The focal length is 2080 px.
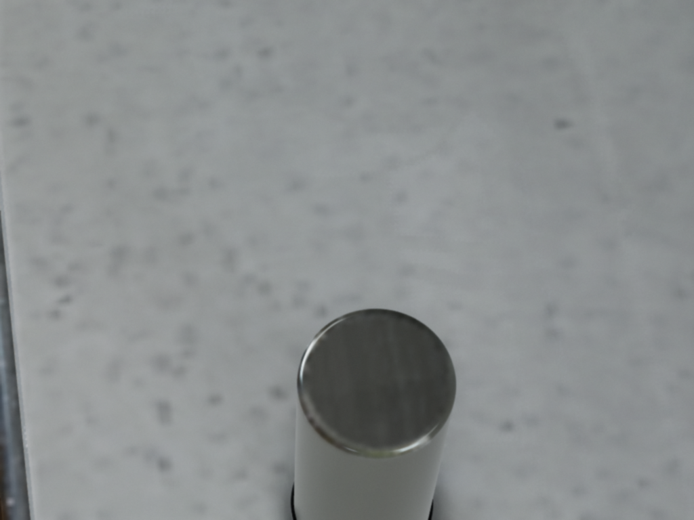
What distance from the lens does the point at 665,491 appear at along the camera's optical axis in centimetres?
48.6

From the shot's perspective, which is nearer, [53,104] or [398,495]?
[398,495]

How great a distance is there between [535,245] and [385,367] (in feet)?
0.368

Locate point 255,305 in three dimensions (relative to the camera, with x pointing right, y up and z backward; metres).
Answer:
(-0.022, -0.011, -0.502)

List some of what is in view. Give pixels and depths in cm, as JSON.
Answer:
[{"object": "metallic cylinder", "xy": [385, 438], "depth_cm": 40.2}]

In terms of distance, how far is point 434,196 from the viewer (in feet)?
1.690

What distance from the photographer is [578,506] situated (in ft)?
1.586

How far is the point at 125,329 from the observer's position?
1.634 ft

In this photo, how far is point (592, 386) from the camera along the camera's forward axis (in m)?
0.496

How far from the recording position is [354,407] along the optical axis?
404 mm

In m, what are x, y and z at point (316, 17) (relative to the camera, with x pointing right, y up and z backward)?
(-0.008, 0.062, -0.535)

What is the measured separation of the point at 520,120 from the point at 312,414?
14.6 centimetres

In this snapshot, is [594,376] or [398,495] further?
[594,376]

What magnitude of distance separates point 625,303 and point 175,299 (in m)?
0.109

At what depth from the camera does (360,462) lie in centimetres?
40.5

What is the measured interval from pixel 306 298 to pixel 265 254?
0.015m

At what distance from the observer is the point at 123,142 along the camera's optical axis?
519 mm
